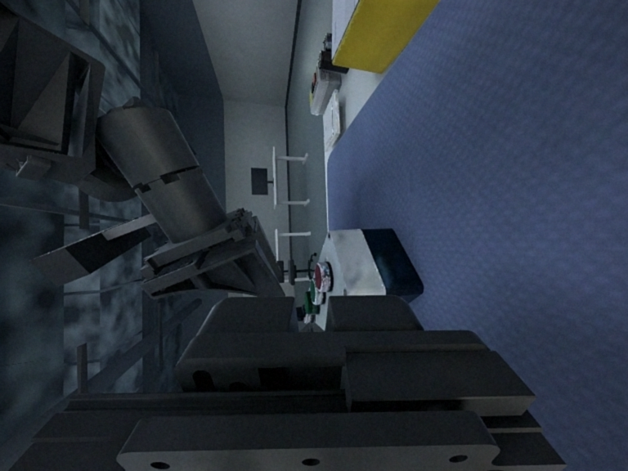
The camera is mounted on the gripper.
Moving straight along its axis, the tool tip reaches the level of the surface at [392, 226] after 8 cm.
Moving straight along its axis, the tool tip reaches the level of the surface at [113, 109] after 6 cm.
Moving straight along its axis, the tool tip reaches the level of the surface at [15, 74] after 3 cm.
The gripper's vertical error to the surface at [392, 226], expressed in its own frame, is 5 cm up.
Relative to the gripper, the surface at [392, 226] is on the right.
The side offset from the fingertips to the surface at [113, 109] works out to 14 cm left.
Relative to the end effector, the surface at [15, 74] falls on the left.
